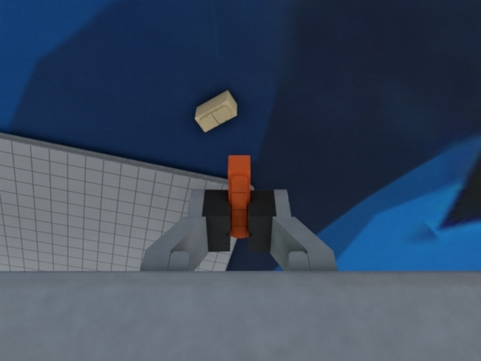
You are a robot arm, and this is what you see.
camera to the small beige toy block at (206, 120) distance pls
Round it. Close to 16 centimeters.
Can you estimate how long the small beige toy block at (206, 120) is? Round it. Somewhere around 2 centimeters.
